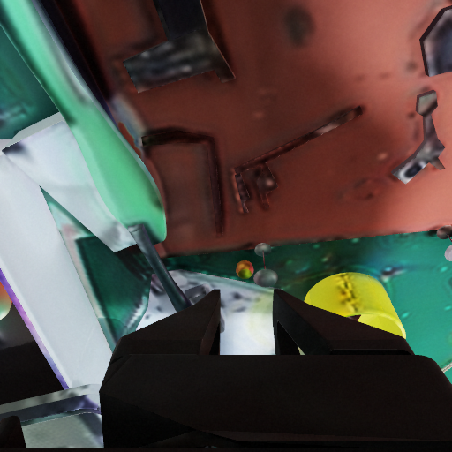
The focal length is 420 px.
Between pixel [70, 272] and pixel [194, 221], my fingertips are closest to pixel [194, 221].
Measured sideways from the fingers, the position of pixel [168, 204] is 3.1 centimeters left.
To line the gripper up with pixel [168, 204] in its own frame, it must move 3.9 centimeters up.
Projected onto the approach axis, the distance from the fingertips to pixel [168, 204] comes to 0.8 centimeters.
